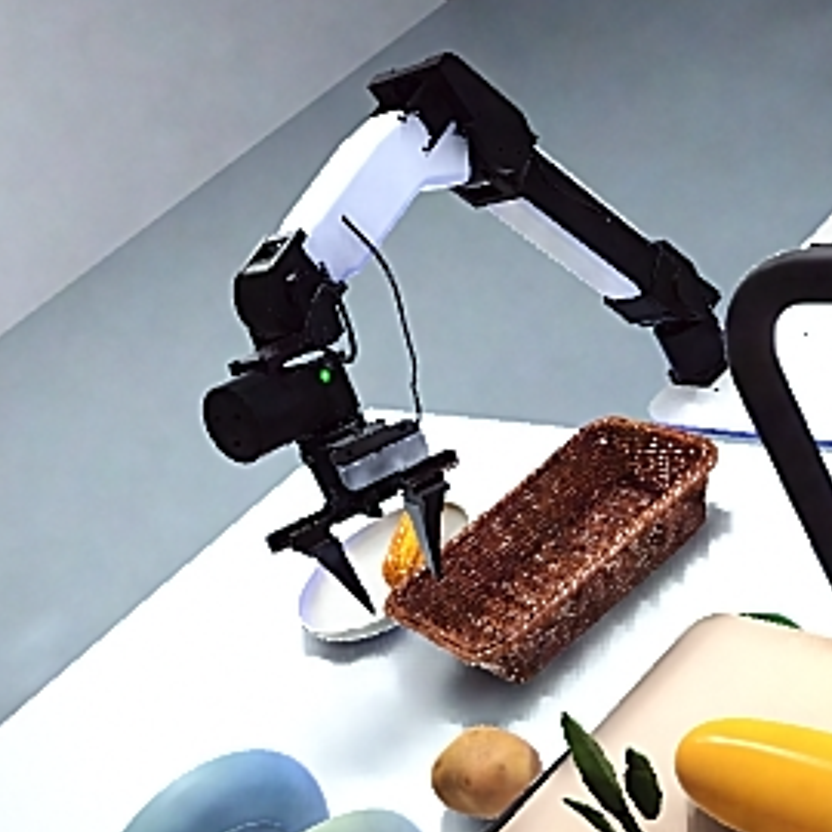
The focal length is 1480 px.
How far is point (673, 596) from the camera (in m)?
1.211
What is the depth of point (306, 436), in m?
1.126
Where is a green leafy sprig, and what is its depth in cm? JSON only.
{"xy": [596, 784], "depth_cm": 46.3}
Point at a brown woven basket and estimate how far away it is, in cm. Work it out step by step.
Location: (528, 580)
Edge pixels: (442, 649), (693, 434)
Span in the image = √((693 − 442)² + (649 − 434)²) = 330 px
True span ≈ 28.5 cm
Distance from the camera = focal length × true span / span in the image = 1480 × 28.5 / 330 = 127.8 cm
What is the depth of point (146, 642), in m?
1.599
